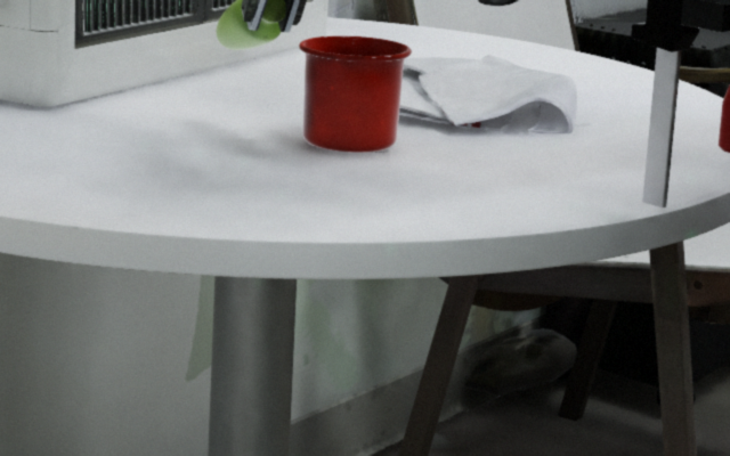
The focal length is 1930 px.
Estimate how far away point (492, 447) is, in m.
2.953
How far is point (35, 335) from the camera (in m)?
2.270
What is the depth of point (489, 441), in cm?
297.5
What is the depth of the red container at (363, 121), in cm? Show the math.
Actual size ≈ 7.9 cm
Edge pixels: (304, 94), (401, 94)
Size in pixels = 401 − 304 = 97 px
Depth = focal length × actual size ÷ size in pixels = 1930 × 7.9 ÷ 97 = 157.2 cm
